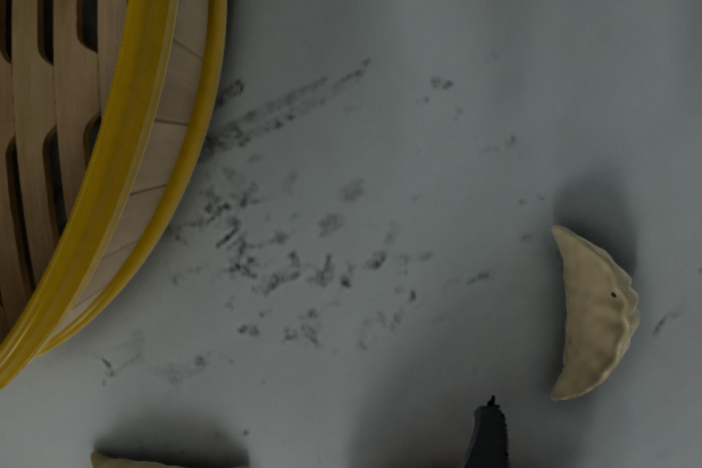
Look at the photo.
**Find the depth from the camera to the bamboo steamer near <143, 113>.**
101 millimeters

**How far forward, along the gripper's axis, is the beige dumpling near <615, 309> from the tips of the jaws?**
51 millimeters

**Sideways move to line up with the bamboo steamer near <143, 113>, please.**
left: 98 millimeters

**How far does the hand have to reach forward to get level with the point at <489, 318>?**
71 millimeters

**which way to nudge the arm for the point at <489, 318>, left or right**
left

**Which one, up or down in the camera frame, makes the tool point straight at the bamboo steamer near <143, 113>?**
up

